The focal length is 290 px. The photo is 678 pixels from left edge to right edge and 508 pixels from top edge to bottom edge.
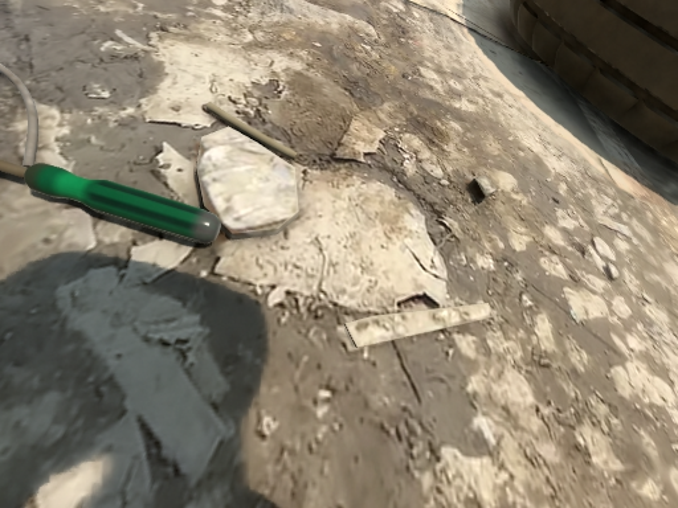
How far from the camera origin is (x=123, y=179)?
0.204m

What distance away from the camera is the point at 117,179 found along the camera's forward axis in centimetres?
20.3

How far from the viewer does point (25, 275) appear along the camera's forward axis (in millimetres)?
157

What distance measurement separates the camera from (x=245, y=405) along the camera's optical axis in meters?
0.156

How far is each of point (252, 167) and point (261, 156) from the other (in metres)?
0.015

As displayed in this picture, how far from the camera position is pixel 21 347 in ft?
0.463

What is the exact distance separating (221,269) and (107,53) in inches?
9.67

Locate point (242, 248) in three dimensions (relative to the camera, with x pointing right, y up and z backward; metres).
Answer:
(-0.067, 0.004, -0.204)

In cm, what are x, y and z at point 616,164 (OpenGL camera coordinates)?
(46.3, 14.9, -48.9)

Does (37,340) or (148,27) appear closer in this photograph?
(37,340)

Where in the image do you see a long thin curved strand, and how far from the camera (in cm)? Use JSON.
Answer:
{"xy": [24, 91], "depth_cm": 21.1}

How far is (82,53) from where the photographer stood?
0.257 m

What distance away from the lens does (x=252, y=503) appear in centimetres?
13.6

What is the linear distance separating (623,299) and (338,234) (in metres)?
0.306

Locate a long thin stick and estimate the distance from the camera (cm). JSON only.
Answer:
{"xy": [211, 109], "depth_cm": 26.0}

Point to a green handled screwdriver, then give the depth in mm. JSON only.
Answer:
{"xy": [158, 211], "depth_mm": 175}

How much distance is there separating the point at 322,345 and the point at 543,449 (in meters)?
0.160

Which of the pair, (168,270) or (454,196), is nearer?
(168,270)

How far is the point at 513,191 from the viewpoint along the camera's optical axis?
0.349 meters

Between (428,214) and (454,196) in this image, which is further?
(454,196)
